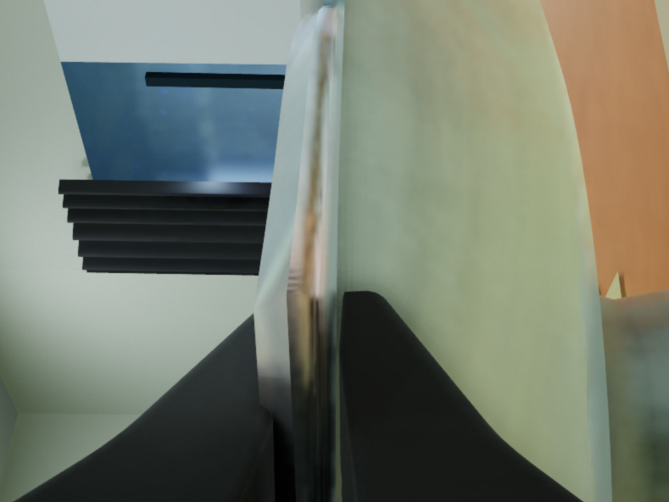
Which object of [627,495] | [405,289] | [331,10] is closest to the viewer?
[331,10]

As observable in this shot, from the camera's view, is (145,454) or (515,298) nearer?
(145,454)

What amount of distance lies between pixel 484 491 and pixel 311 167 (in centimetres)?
2.1

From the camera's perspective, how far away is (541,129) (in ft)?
0.376

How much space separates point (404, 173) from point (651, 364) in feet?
0.315

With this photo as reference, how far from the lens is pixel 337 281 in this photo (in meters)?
0.094

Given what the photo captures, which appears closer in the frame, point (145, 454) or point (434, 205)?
point (145, 454)

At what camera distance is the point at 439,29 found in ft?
0.376

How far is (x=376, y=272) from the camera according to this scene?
0.316 ft

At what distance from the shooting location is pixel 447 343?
0.098 metres

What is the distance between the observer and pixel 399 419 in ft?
0.167

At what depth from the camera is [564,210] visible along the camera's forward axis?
111 mm

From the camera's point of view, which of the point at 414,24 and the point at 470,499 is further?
the point at 414,24

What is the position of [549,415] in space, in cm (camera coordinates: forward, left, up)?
(10.2, -2.2, -1.7)

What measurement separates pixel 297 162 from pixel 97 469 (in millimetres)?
20

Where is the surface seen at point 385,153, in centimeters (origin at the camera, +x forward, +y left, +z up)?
(10.2, -0.5, 1.0)

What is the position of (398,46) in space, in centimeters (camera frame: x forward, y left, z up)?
(11.0, -0.7, 2.3)

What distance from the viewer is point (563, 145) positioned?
0.116 meters

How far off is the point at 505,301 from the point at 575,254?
0.040 feet

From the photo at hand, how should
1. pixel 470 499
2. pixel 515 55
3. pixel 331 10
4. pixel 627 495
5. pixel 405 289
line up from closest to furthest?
pixel 470 499, pixel 331 10, pixel 405 289, pixel 515 55, pixel 627 495

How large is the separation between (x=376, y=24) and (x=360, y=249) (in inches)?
1.12

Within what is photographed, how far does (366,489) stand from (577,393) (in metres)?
0.066

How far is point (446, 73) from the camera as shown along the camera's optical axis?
111mm
